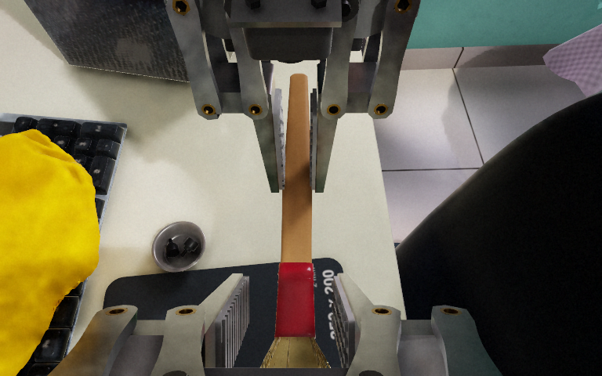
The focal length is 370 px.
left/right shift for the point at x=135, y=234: Left 6 in.
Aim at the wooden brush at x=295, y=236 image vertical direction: Up.
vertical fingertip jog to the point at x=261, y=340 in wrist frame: Down 3 in.
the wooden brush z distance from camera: 8 in.
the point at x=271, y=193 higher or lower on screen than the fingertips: Higher.
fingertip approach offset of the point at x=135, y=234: 6 in.
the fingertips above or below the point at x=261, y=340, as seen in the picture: Above.
